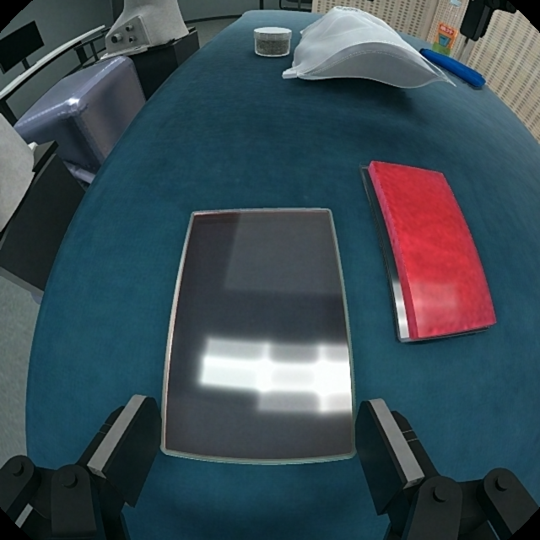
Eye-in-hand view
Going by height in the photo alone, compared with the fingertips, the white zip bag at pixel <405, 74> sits higher.
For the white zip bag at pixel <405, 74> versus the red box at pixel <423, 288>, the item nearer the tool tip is the red box.
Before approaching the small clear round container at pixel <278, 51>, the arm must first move 1.6 centimeters right and 31.6 centimeters up.
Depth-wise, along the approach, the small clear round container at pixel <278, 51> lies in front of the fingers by 24.4 centimeters.
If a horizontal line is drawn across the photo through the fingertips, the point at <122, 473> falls below it.
